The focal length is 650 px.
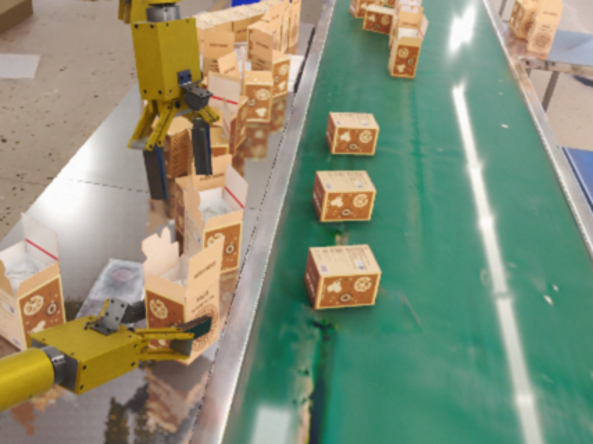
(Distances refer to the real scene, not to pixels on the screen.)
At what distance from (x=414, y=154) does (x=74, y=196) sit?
0.767m

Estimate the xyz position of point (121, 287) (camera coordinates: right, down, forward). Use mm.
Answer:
(-277, 104, 1046)

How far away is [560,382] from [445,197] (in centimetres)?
50.7

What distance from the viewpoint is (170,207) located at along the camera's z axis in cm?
125.5

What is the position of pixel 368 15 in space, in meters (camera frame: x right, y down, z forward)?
(0.249, -0.710, 2.233)

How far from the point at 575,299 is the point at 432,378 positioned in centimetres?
36.1

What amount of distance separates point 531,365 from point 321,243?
0.416 metres

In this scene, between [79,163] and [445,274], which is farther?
[79,163]

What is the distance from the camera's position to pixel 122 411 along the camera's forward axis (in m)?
0.863

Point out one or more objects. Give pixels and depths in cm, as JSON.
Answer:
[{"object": "closed tan box", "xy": [354, 286], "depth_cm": 105.0}]

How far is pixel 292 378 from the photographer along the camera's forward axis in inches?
36.99

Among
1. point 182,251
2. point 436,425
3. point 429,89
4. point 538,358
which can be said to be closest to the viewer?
point 436,425

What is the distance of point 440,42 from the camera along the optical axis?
88.40 inches

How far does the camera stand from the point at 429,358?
3.279 feet

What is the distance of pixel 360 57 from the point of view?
203.7 centimetres

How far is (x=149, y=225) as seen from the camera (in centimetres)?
120.0

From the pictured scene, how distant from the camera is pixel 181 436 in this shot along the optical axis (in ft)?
2.760

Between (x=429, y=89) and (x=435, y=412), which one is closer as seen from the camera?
(x=435, y=412)
